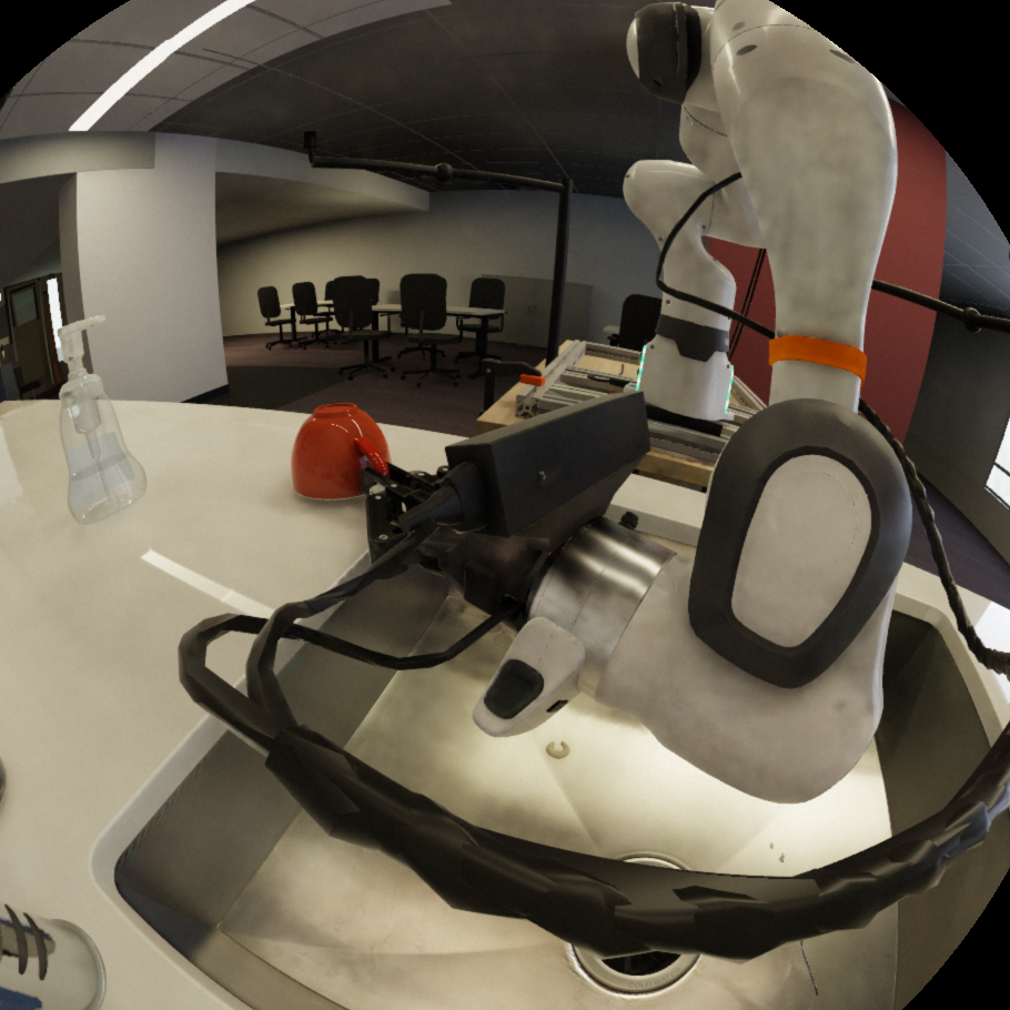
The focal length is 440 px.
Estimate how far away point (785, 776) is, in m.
0.13
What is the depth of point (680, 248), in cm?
44.3
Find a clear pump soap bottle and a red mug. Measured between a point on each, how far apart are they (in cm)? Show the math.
Clear pump soap bottle: pixel (92, 496), depth ≈ 31.1 cm
Red mug: pixel (343, 436), depth ≈ 33.3 cm
Offset across the image ≈ 24.7 cm
Depth offset = 33.3 − 31.1 = 2.2 cm
Distance = √(offset across the image² + depth offset²) = √(24.7² + 2.2²) = 24.8 cm
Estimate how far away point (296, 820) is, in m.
0.29
